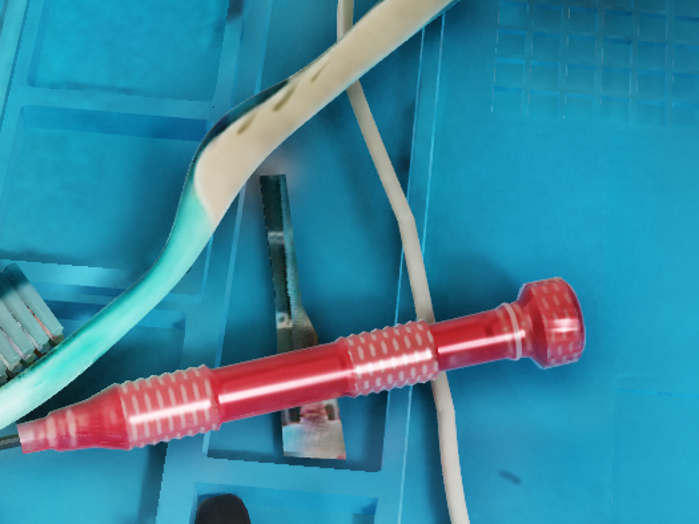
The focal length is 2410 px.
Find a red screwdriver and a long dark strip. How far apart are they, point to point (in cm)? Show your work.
Red screwdriver: at (153, 420), depth ≈ 39.4 cm
Long dark strip: at (285, 278), depth ≈ 42.7 cm
Gap across the image ≈ 3.0 cm
Depth gap = 42.7 − 39.4 = 3.3 cm
Distance = √(gap across the image² + depth gap²) = √(3.0² + 3.3²) = 4.5 cm
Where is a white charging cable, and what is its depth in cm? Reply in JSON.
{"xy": [396, 189], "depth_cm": 43.1}
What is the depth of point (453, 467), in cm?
40.2
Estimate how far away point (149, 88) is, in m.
0.45
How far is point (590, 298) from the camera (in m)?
0.43
